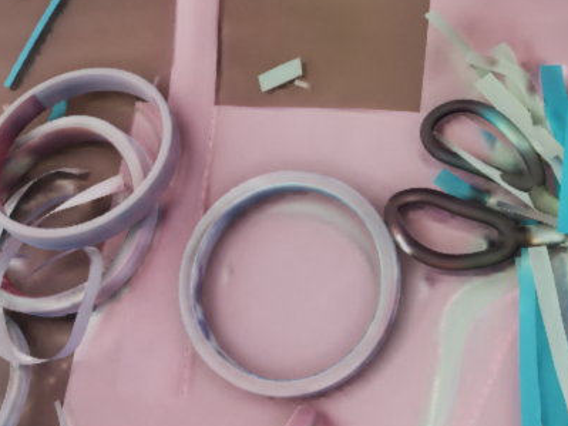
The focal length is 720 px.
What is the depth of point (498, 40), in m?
0.300
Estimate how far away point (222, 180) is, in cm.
31.4
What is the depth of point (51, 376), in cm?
31.0
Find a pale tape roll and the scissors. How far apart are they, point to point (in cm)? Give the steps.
Pale tape roll: pixel (355, 201), depth ≈ 28.4 cm
Scissors: pixel (488, 257), depth ≈ 26.5 cm
Difference across the image ≈ 5.2 cm
Depth difference = 28.4 - 26.5 = 1.9 cm
Straight-line distance = √(difference across the image² + depth difference²) = √(5.2² + 1.9²) = 5.5 cm
